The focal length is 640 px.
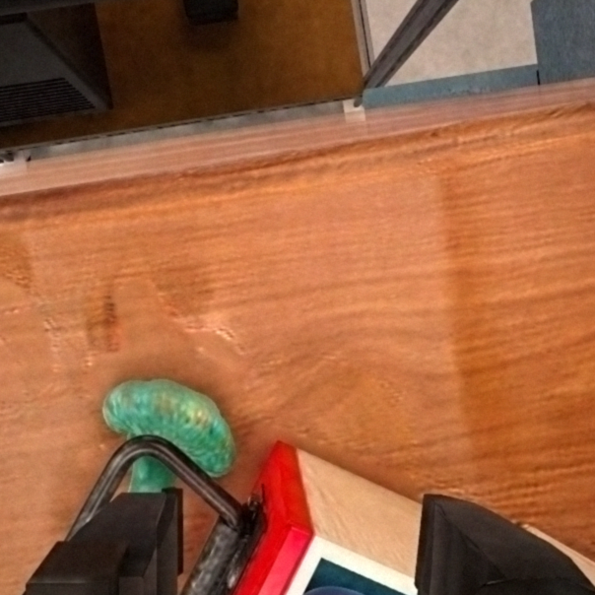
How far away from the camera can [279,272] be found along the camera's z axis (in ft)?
0.907

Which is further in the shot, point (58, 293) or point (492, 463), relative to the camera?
point (492, 463)

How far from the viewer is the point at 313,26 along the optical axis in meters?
0.754

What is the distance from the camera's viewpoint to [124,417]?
9.99 inches

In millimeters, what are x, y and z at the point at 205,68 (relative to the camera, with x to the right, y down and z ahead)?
(-108, -270, 748)

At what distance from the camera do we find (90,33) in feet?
2.176

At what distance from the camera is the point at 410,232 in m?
0.280

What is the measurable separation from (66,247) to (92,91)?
43.2cm

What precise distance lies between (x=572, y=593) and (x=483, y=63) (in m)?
0.967

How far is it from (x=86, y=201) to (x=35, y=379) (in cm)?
7.9

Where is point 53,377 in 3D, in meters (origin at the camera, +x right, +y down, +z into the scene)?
(-0.104, 0.034, 0.273)

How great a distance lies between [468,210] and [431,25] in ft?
1.062

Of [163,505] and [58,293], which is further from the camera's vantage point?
[58,293]

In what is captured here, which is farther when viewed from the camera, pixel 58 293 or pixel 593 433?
pixel 593 433

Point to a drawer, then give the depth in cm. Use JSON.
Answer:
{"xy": [246, 554], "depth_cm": 22.6}

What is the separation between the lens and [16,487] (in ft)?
0.903

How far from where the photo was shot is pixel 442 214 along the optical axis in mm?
280

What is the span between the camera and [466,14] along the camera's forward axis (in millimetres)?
931
